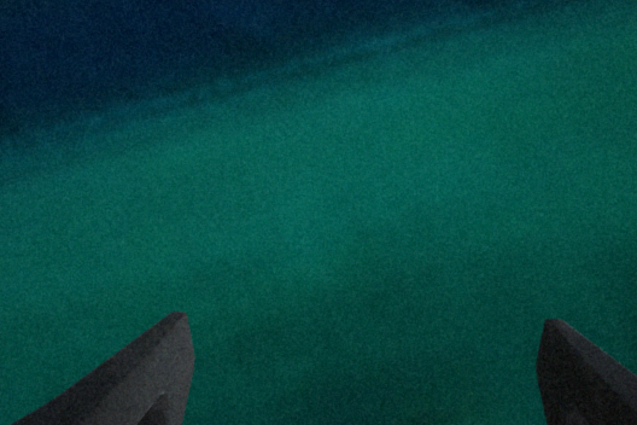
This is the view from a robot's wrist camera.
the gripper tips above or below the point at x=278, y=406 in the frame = above
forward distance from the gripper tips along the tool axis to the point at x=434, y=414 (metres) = 0.046
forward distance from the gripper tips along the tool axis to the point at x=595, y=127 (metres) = 0.109
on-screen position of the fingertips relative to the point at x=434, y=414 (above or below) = above
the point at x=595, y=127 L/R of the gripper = right
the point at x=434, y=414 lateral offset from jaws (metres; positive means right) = +0.026
